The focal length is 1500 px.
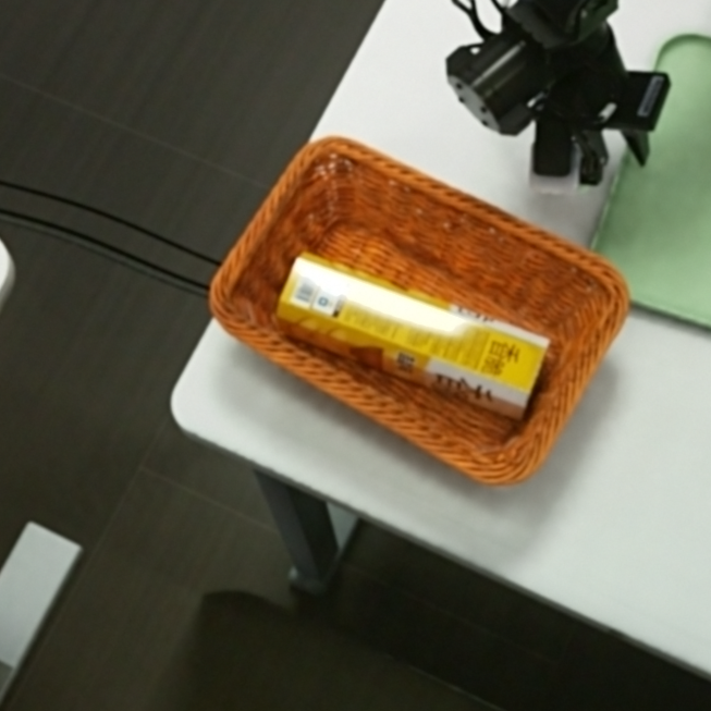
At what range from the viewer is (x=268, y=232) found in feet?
3.934

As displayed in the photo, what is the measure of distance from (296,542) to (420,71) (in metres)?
0.613

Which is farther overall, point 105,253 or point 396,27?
point 105,253

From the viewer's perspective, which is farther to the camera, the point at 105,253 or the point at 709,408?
the point at 105,253

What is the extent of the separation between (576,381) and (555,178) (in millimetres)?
159

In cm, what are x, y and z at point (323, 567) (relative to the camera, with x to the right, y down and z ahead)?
(-3.9, 26.1, 186.1)

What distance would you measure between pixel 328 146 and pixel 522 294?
0.200 metres

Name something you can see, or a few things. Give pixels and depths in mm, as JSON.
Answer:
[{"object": "yellow food box", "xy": [481, 351], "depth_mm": 1173}]

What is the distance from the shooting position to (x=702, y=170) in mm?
1286

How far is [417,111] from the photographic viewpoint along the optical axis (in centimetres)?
132.4

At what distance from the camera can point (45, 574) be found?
76.07 inches

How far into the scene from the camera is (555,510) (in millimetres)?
1201

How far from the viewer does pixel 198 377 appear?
125.2 cm

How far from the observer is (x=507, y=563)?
118.8cm

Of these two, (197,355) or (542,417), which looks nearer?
(542,417)

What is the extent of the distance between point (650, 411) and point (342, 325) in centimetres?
26.2

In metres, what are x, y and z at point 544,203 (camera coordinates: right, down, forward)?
(0.163, -0.131, 1.289)

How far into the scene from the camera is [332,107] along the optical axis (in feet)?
4.363
